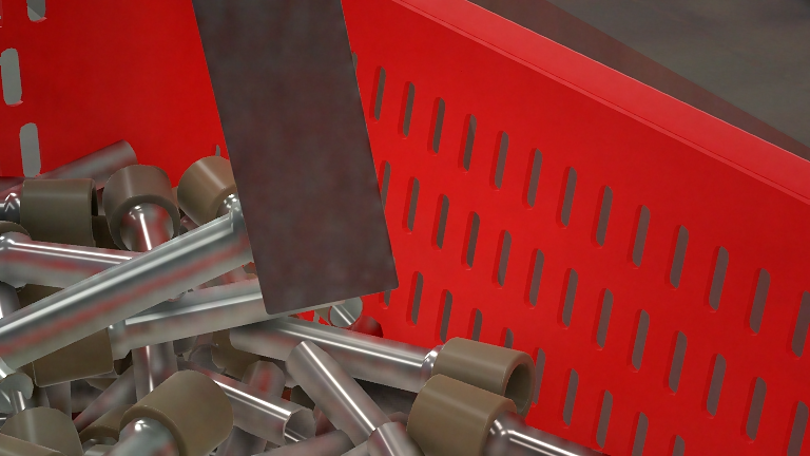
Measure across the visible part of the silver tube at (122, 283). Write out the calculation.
Physical size ~ 1.2 cm
Opposite edges: (113, 266), (137, 313)
Size in the image = sqrt((137 - 113)**2 + (313 - 266)**2) = 53 px
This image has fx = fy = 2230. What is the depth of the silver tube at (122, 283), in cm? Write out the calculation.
Distance = focal length * physical size / size in the image = 2230 * 1.2 / 53 = 50.5 cm
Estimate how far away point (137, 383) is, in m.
0.604
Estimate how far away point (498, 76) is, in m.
0.604
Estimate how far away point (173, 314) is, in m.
0.599
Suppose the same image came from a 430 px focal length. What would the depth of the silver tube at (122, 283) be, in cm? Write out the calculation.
Distance = focal length * physical size / size in the image = 430 * 1.2 / 53 = 9.7 cm
